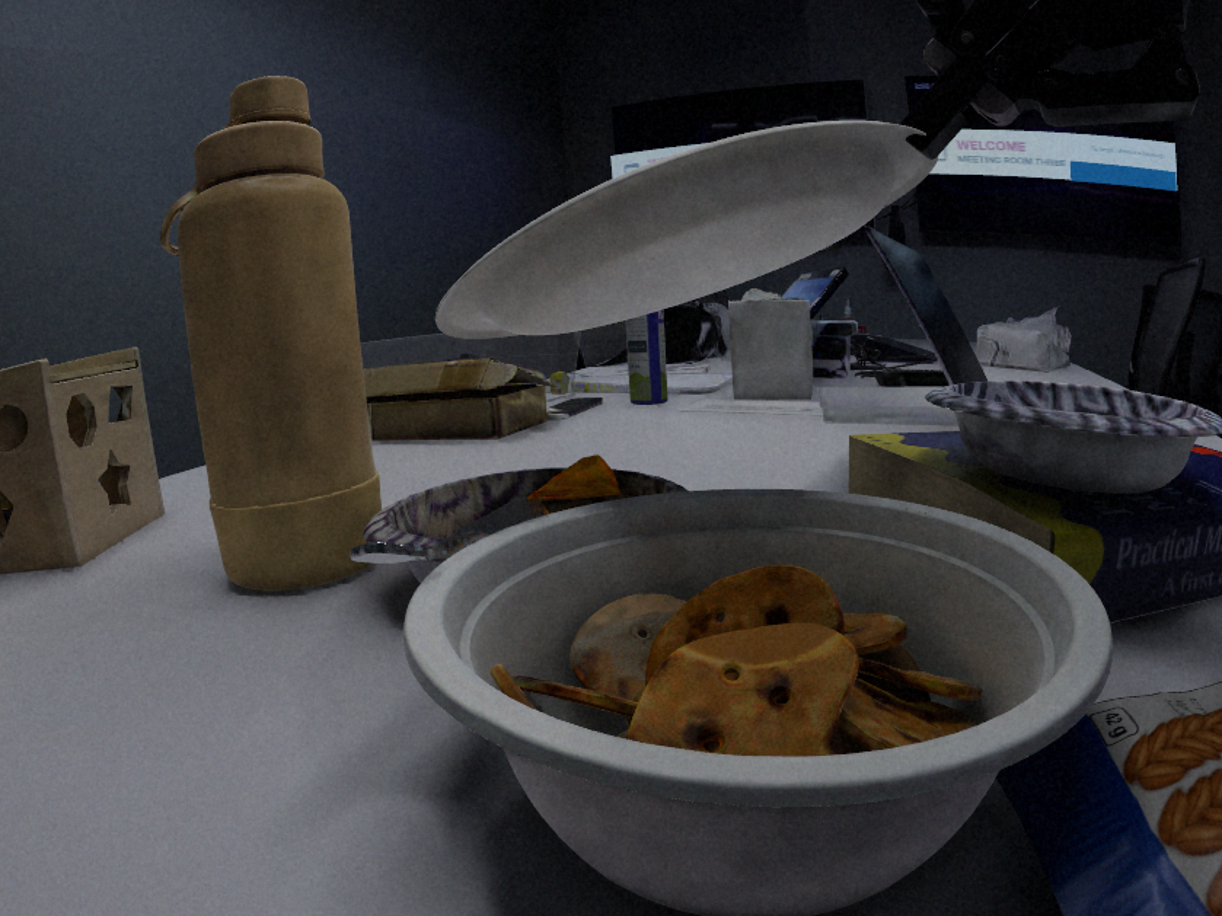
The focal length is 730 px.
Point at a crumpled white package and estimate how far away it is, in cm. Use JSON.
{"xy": [992, 345], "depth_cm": 141.5}
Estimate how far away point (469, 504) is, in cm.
38.0
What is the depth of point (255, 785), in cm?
19.0
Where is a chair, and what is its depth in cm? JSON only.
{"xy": [1183, 340], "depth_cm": 133.9}
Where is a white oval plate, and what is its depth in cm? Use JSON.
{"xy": [704, 232], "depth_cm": 21.9}
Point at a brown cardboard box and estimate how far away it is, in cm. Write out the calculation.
Location: (401, 414)
Opposite edges: (460, 358), (461, 439)
Size in the image = √((461 - 460)² + (439 - 358)²) = 81 px
Actual size ≈ 8.8 cm
Distance from the camera = focal length × actual size / size in the image = 730 × 8.8 / 81 = 79.3 cm
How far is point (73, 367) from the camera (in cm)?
50.4
